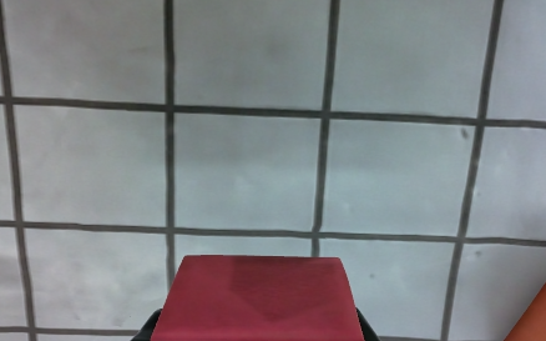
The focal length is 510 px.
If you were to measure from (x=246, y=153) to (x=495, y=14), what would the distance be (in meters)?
0.084

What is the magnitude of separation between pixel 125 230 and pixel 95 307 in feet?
0.102

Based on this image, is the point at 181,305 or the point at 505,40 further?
the point at 505,40

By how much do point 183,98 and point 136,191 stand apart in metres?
0.034

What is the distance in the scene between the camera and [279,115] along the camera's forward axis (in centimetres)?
15.7

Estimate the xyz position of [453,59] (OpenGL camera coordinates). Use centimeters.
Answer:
(5.4, 3.3, -15.3)

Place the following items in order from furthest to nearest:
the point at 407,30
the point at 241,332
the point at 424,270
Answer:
the point at 424,270, the point at 407,30, the point at 241,332

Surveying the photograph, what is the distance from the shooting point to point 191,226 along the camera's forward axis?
0.539 feet

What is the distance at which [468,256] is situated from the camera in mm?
171

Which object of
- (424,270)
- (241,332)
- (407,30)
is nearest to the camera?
(241,332)

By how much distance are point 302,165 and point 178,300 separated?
77 mm

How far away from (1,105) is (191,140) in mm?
57

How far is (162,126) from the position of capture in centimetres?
15.5

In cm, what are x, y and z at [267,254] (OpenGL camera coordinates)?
(-0.2, -2.8, -16.8)

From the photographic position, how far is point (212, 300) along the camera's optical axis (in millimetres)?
94

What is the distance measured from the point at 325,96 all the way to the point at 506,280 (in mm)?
89

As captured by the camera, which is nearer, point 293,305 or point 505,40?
point 293,305

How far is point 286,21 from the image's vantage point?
148 millimetres

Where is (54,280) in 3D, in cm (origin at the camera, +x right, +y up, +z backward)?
(-7.2, -3.6, -16.9)

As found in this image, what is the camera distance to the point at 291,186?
0.163 meters

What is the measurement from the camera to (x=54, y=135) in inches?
6.15

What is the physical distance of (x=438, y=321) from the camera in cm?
17.8
